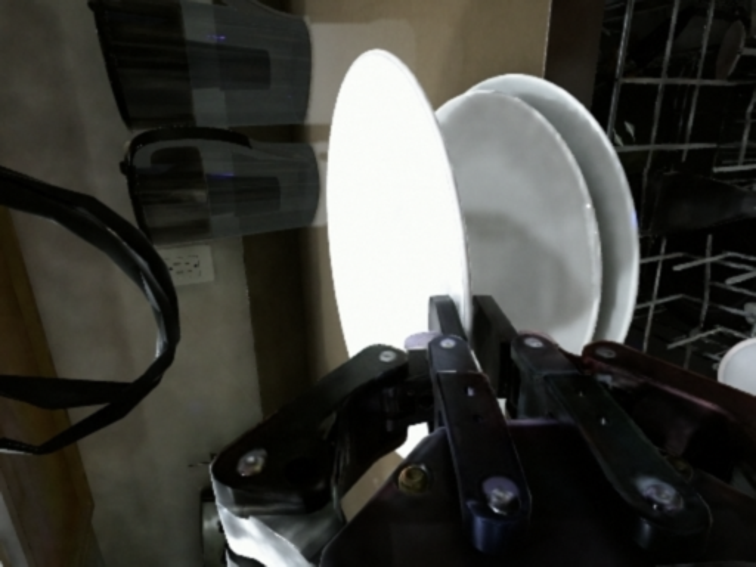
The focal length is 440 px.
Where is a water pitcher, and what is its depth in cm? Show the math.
Position in the image: (182, 163)
Edge pixels: (128, 192), (317, 165)
Size in the image = √((317 − 128)² + (192 − 165)²) = 191 px
Physical size ≈ 25.5 cm
Depth = focal length × physical size ÷ size in the image = 440 × 25.5 ÷ 191 = 58.7 cm
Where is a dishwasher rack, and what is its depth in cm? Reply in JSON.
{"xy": [693, 201], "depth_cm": 44.2}
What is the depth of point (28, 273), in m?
0.705
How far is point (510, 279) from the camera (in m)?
0.263
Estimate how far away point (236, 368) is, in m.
0.898
